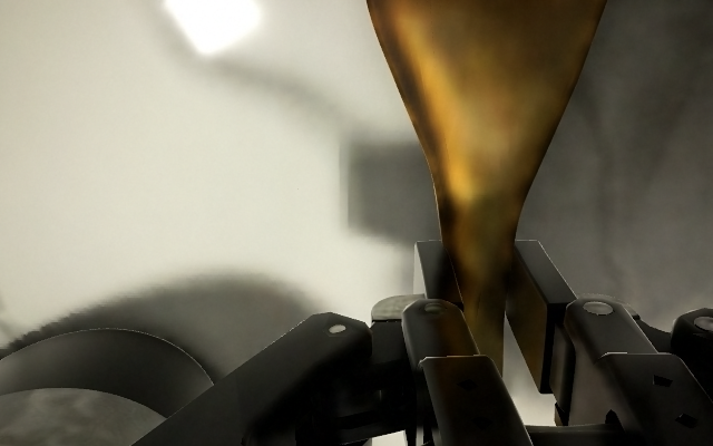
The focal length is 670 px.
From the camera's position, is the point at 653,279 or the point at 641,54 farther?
the point at 653,279

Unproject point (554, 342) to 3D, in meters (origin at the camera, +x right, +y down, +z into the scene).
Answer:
(0.040, 0.024, 0.136)

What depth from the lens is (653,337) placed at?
0.127m

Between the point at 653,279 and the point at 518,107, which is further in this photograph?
the point at 653,279

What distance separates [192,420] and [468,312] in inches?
3.54

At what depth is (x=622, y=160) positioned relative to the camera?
0.635 ft

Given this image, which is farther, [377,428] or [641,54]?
[641,54]

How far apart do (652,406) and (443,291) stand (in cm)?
5.5

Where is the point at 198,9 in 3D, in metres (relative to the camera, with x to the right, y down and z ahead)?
(-0.042, -0.057, 0.178)

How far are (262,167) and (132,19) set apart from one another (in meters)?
0.053

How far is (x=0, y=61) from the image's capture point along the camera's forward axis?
0.184m

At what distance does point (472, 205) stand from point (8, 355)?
165mm

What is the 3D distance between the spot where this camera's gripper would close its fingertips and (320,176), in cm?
5.5

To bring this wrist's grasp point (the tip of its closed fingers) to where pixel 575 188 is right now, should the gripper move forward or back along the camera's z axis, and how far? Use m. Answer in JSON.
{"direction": "forward", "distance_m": 0.025}

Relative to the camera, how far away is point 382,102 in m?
0.187

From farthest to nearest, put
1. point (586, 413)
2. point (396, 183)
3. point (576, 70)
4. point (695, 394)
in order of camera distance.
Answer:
1. point (396, 183)
2. point (576, 70)
3. point (586, 413)
4. point (695, 394)

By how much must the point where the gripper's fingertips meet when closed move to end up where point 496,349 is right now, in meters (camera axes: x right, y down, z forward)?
(0.006, 0.020, 0.002)

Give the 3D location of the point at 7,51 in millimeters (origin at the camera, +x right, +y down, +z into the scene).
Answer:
(-96, -47, 183)

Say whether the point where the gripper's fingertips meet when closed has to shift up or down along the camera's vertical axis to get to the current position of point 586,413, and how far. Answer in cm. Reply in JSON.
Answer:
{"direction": "down", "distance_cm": 1.9}

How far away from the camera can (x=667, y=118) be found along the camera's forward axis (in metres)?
0.189

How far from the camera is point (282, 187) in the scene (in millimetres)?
198

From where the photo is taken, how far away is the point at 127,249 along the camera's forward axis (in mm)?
207

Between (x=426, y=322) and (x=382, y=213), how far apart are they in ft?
0.270

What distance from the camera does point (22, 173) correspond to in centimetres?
19.7

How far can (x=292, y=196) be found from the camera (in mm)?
199

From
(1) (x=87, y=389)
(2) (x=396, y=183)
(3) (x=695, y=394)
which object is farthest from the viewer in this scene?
(2) (x=396, y=183)
